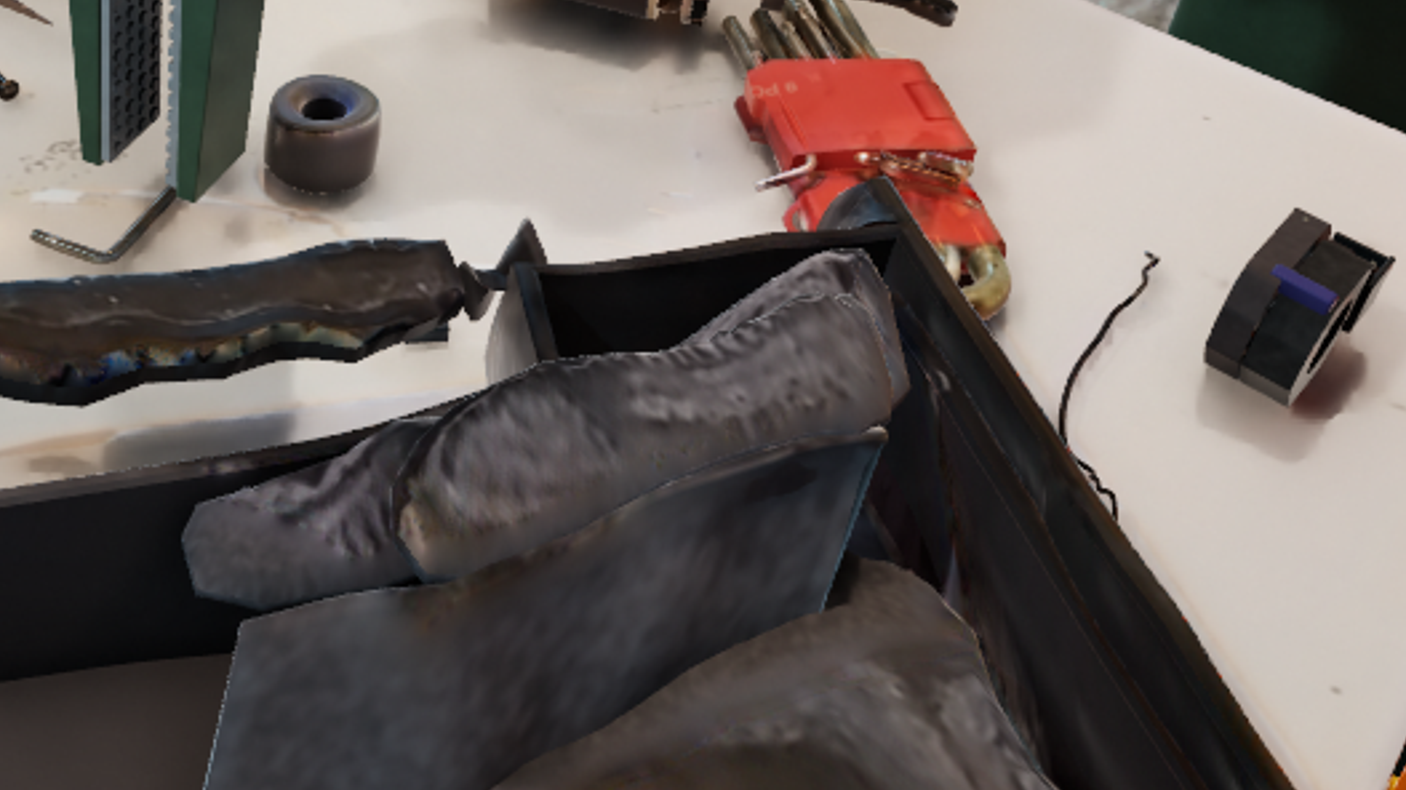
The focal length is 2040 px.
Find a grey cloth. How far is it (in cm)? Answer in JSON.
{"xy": [721, 479], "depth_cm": 34.3}
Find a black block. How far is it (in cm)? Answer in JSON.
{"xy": [1284, 289], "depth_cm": 43.1}
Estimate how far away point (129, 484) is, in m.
0.33
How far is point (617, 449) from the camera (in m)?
0.34
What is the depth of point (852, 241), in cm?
39.6
